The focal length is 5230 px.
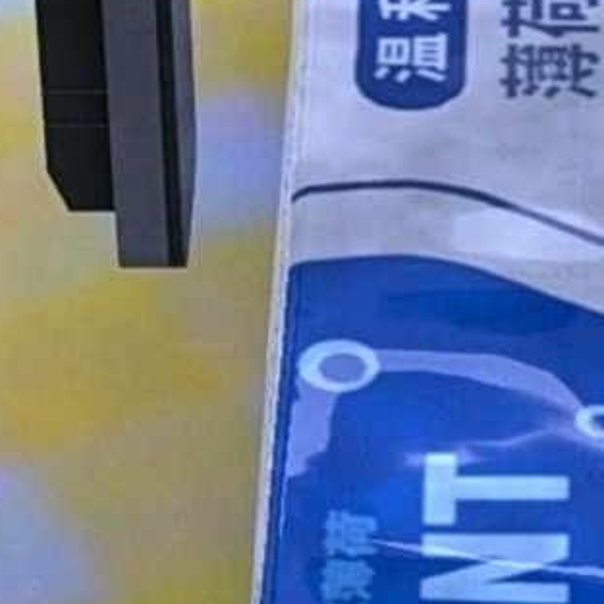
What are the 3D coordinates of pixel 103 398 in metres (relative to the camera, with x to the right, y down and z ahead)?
(-0.023, 0.011, 0.593)

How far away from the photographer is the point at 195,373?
0.60 m

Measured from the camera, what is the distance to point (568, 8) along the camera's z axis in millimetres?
573

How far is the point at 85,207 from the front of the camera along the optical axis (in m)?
0.52

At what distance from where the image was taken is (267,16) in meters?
0.65

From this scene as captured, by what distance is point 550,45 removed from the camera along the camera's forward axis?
1.863 feet

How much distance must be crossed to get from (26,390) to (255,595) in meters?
0.05

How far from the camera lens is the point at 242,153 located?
629 millimetres

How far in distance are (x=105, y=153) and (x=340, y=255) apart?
0.03 metres

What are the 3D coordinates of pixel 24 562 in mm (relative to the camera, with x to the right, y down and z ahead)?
(-30, 28, 571)

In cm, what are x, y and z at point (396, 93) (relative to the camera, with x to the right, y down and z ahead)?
(1.0, -2.2, 56.2)

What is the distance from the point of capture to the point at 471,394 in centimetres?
52.1

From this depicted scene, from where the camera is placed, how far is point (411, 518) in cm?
50.8

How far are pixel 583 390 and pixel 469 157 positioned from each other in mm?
41

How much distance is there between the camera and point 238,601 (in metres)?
0.56
